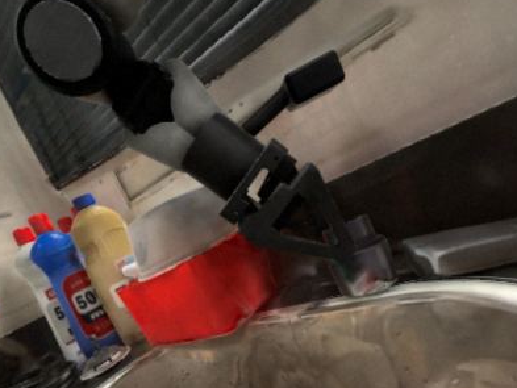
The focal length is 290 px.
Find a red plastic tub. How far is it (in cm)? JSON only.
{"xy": [197, 304], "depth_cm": 30.4}
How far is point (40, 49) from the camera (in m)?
0.190
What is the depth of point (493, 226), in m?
0.214
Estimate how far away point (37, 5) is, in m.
0.183
